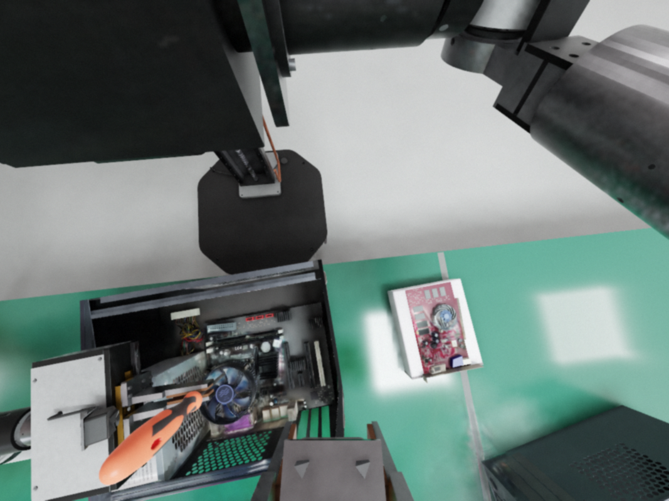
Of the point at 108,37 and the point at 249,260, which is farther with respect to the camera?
the point at 249,260

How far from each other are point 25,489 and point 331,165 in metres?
1.448

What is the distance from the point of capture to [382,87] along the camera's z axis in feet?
4.839

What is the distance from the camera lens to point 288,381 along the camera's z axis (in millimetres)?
465

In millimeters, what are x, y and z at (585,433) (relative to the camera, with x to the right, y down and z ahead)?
(493, 360, 481)

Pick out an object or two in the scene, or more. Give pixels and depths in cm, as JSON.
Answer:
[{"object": "white flat box", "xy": [395, 304], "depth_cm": 48.8}, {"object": "blue cpu cooler fan", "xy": [236, 386], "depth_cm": 43.1}, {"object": "red graphics card", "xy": [447, 356], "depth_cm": 47.4}, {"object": "orange screwdriver", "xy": [155, 433], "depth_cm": 18.2}]

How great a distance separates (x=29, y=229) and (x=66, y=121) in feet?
5.533

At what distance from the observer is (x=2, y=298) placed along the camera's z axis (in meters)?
1.194

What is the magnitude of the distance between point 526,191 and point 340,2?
1.645 m

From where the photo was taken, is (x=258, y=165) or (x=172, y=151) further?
(x=258, y=165)

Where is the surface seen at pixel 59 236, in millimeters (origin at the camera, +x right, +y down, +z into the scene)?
(-1467, -74, 1254)

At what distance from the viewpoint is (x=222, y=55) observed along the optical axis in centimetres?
19.8

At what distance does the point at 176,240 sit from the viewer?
1.277 meters

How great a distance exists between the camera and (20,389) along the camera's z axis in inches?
18.65

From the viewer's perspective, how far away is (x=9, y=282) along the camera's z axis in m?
1.207

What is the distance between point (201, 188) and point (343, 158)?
772 millimetres

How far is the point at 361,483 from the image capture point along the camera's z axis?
0.062m

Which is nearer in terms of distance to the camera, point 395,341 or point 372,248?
point 395,341
